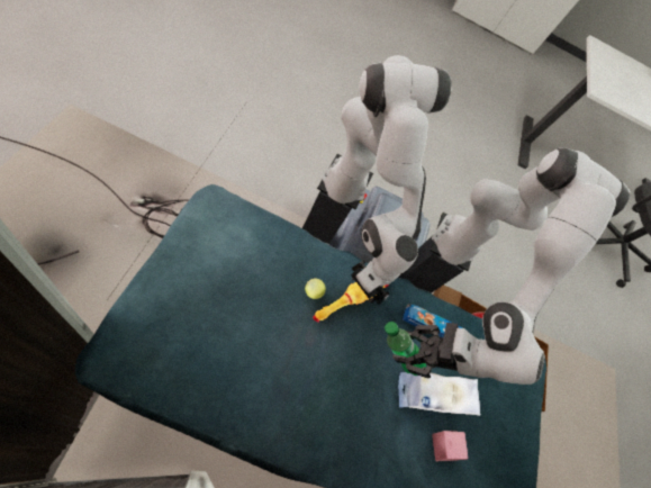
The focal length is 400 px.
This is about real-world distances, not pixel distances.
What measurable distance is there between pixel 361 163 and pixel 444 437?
2.911ft

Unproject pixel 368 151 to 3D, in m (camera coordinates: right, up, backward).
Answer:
(0.145, 0.316, -1.352)

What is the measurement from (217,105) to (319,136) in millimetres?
681

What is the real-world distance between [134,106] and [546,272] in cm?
233.9

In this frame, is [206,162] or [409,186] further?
[206,162]

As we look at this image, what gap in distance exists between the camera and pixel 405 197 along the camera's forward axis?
1.118 m

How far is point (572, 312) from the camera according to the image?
8.501 ft

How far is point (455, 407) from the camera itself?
119.2 centimetres

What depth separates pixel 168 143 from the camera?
90.55 inches

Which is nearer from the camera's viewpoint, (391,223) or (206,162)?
(391,223)

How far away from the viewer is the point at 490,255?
8.554ft

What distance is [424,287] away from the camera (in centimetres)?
175.4

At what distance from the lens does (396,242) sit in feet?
3.451

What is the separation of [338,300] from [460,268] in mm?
548

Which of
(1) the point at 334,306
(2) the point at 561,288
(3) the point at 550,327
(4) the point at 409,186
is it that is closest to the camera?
(4) the point at 409,186

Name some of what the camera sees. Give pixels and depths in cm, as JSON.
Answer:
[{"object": "yellow rubber chicken", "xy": [359, 295], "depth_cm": 132.4}, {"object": "pink cube", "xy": [452, 440], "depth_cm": 117.4}, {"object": "green plastic bottle", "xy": [406, 349], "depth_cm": 102.0}, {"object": "white package", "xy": [436, 387], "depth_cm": 119.5}]

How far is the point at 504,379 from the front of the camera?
0.895m

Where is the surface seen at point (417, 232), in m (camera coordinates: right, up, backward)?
(0.267, 0.034, -1.153)
